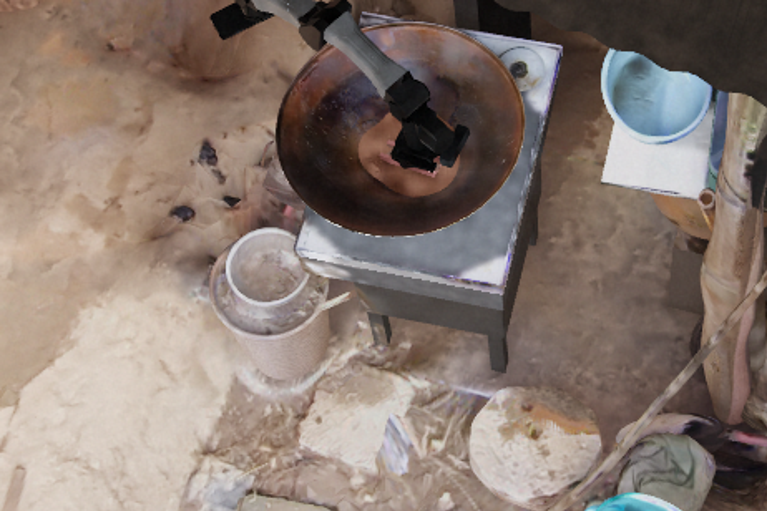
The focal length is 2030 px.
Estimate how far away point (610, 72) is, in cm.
427.3
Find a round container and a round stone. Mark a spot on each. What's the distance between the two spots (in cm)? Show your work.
Round container: pixel (273, 259), depth ~ 469.5 cm
Round stone: pixel (547, 453), depth ~ 475.5 cm
Offset across the image ~ 78.3 cm
Depth offset = 475.5 - 469.5 = 6.0 cm
Total distance = sqrt(offset across the image**2 + depth offset**2) = sqrt(78.3**2 + 6.0**2) = 78.5 cm
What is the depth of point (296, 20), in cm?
421.0
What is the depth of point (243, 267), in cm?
467.4
